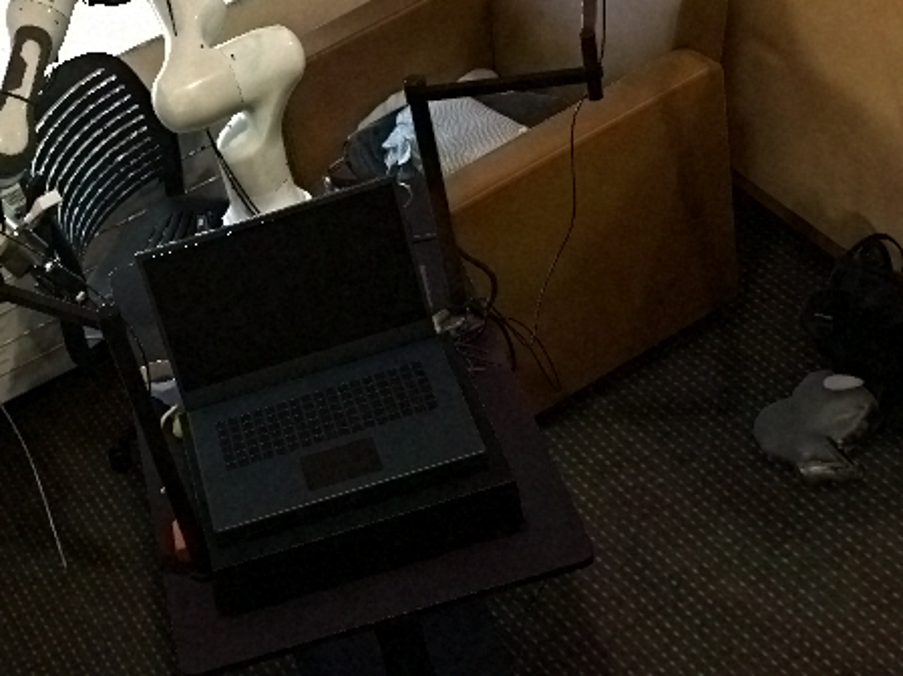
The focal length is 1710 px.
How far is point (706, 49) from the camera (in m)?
3.302
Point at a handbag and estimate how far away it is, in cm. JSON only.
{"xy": [855, 314], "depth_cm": 322.5}
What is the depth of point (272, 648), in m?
2.389
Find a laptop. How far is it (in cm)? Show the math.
Location: (326, 357)
Edges: (254, 217), (344, 504)
Size in pixels = √((344 − 254)² + (504 − 217)²) = 301 px
True size ≈ 44.6 cm
Depth = focal length × true size / size in pixels = 1710 × 44.6 / 301 = 253.4 cm
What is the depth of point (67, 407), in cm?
402.0
